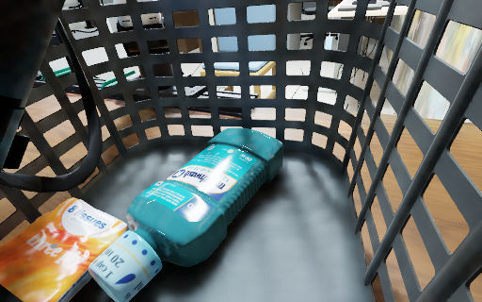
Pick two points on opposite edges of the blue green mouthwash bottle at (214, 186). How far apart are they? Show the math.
Real size ~ 13.6 cm
Edges: (150, 246), (271, 136)
Size in pixels = sqrt((271 - 150)**2 + (246 - 136)**2) = 164 px
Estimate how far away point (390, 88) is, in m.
0.14
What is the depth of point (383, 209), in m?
0.13
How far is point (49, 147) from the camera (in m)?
0.20
